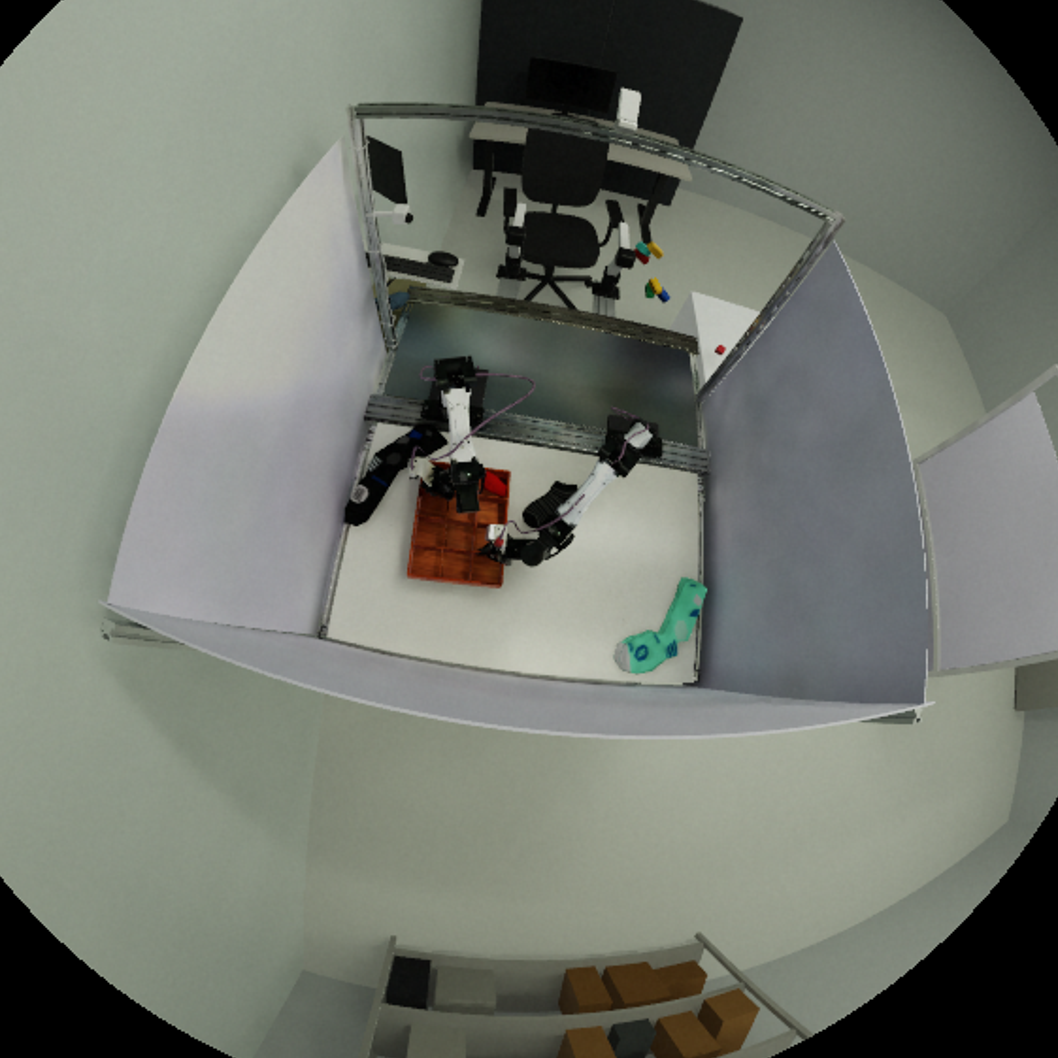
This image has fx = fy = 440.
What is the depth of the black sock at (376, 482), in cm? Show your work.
Real span ≈ 39.3 cm
Endpoints: (345, 513), (434, 426)
Apparent span = √((434 − 345)² + (513 − 426)²) = 124 px
Depth = focal length × real span / apparent span = 440 × 39.3 / 124 = 139.5 cm
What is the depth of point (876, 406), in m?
0.670
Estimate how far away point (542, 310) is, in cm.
165.3
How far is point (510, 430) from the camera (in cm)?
144.5
